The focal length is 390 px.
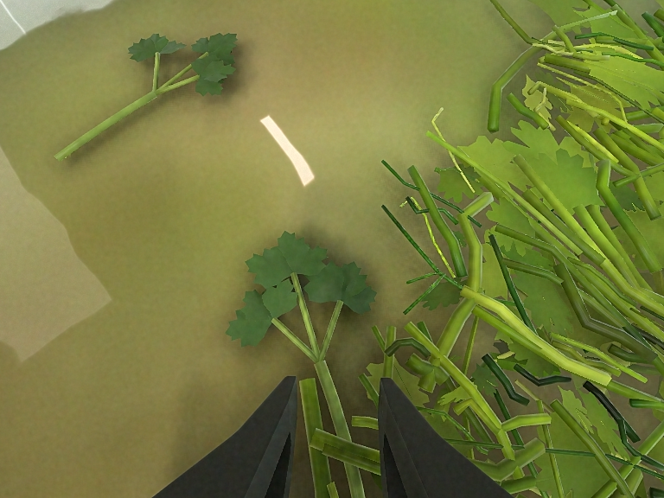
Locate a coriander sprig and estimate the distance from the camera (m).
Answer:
(328, 280), 0.135 m

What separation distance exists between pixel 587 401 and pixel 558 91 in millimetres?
134

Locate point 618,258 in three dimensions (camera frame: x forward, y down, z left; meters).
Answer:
(0.138, 0.004, -0.103)

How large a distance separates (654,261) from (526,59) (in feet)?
0.361

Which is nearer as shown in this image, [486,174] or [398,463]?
[398,463]

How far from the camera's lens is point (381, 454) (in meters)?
0.103

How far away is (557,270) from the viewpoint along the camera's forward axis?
0.137 m

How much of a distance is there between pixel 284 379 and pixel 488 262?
0.277 ft

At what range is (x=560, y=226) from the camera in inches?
5.66

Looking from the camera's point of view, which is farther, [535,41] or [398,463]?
[535,41]

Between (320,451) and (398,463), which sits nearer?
(398,463)

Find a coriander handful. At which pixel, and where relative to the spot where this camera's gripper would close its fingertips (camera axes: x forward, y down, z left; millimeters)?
(558, 194), offset (39, -63, -88)

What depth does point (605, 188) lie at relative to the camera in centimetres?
15.0

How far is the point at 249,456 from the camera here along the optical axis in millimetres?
69

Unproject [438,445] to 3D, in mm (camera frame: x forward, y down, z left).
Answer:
(73, 37, -20)

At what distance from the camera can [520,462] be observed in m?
0.110

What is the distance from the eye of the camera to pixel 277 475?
0.095 m

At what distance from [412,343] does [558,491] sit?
57mm

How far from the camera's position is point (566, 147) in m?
0.163
